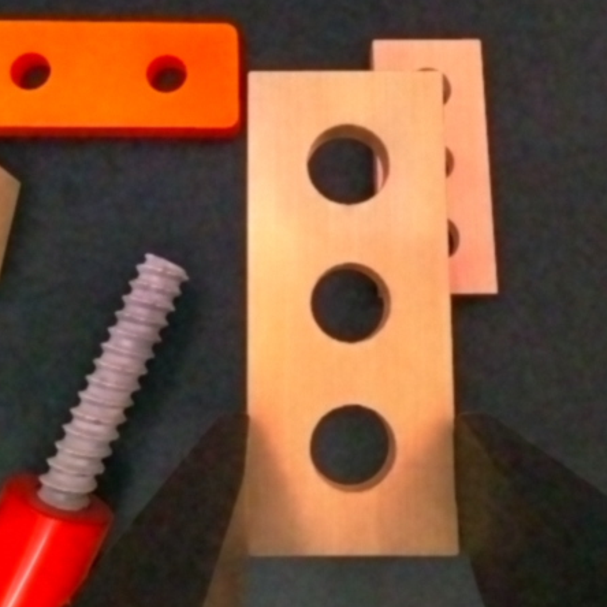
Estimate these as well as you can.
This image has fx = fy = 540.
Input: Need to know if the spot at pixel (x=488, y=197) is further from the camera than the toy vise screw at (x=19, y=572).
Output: Yes
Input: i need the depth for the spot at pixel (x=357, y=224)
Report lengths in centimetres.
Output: 7.9 centimetres
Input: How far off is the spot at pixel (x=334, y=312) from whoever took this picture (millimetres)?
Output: 142 millimetres
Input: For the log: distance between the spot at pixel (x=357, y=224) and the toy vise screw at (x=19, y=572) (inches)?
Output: 3.7 inches
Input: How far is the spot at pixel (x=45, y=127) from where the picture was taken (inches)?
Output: 5.5 inches
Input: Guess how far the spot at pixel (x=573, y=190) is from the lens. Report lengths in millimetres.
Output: 150 millimetres
